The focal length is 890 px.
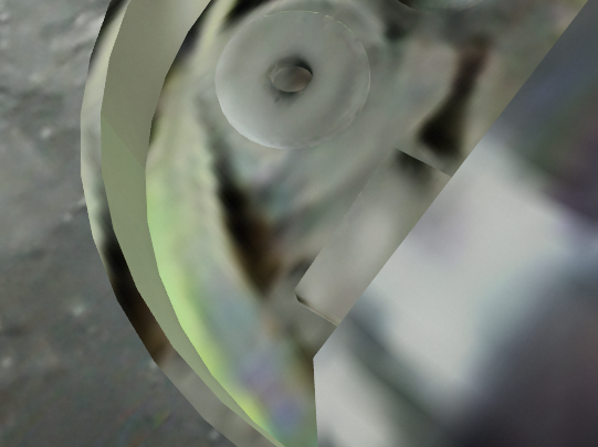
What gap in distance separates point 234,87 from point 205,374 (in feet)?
0.332

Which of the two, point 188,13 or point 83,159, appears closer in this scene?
point 83,159

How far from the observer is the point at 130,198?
0.904 feet

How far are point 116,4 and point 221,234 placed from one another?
79 mm

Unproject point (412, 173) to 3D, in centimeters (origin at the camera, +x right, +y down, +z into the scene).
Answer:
(3.5, -1.5, 27.3)

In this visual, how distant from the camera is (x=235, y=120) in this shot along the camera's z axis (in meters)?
0.292

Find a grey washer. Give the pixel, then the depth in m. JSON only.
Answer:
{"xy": [323, 95], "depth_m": 0.293}

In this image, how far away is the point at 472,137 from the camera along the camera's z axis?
0.950 feet

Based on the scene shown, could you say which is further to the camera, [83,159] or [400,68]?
[400,68]

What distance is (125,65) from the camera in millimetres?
281

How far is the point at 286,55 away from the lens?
0.301 meters

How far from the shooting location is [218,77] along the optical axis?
0.300 m

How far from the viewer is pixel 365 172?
0.288 m

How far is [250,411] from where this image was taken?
0.259 metres

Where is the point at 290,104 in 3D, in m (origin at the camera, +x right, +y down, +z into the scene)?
(-0.003, -0.039, 0.293)

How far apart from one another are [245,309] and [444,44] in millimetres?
114

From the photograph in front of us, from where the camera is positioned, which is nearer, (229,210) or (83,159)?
(83,159)

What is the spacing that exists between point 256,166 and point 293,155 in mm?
12
